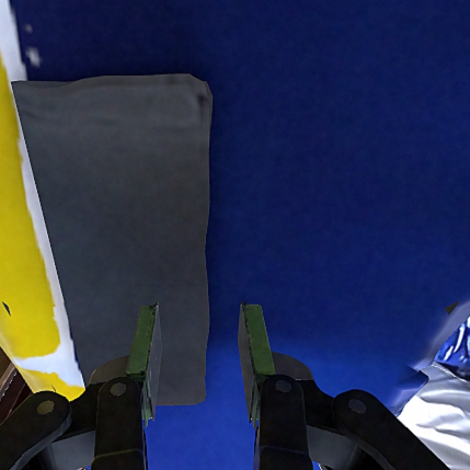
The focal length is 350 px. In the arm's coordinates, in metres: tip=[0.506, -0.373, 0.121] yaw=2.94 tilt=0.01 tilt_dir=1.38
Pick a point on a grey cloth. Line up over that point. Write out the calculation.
Grey cloth: pixel (136, 134)
Where the gripper would land: (199, 282)
Offset right in the picture ~ -0.025 m
Offset up in the picture ~ 0.069 m
Picture right, in the arm's axes = (cos(yaw), sin(yaw)) = (cos(2.94), sin(2.94)) = (-0.980, 0.200)
Picture up, in the arm's axes = (-sin(yaw), cos(yaw)) = (-0.200, -0.980)
Move = offset right * picture right + offset up * picture up = -0.025 * (-0.980, 0.200) + 0.069 * (-0.200, -0.980) = (0.011, -0.073) m
New position = tip + move = (0.506, -0.373) + (0.011, -0.073) = (0.517, -0.446) m
Length of the move = sqrt(0.011**2 + (-0.073)**2) = 0.074 m
Lined up before moving (within 0.02 m)? 0.074 >= 0.02, so no
